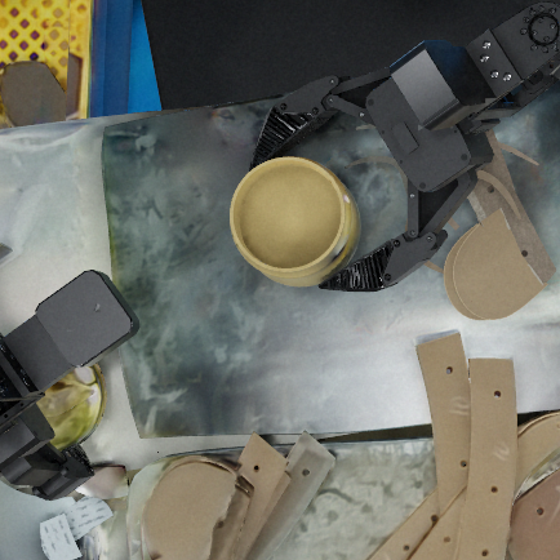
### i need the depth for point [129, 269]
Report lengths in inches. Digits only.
39.9

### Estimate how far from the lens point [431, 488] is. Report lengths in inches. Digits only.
38.4

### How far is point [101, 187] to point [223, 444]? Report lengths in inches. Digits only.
8.5

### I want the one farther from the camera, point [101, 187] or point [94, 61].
point [94, 61]

